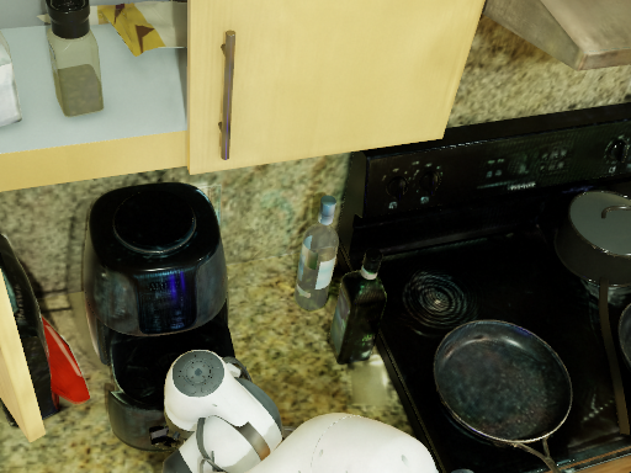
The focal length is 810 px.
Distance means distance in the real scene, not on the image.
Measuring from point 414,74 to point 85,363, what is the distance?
89.2cm

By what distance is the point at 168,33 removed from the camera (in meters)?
1.23

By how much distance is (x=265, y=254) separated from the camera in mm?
1849

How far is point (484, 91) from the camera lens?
1.69 m

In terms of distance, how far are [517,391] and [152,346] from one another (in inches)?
28.71

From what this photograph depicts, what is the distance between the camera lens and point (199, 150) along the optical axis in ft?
3.74

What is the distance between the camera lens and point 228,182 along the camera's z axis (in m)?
1.64

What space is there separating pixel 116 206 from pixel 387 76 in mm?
581

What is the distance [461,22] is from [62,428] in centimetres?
101.9

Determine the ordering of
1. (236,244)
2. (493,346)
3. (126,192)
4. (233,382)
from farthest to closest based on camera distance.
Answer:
(236,244)
(493,346)
(126,192)
(233,382)

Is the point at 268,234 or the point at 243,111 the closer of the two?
the point at 243,111

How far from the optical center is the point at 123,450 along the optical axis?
4.926ft

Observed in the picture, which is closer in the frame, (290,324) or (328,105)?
(328,105)

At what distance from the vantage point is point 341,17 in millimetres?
1048

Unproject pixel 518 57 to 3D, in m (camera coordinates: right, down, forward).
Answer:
(0.411, -0.363, 1.645)

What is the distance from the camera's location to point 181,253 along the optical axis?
1.41m

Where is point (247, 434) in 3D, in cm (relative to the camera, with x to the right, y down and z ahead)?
(-9.1, 26.2, 107.6)

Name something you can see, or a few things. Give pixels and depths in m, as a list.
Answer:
- black frying pan (518, 392): 1.615 m
- clear bottle (318, 283): 1.694 m
- pot (588, 258): 1.798 m
- dark green glass bottle (356, 333): 1.601 m
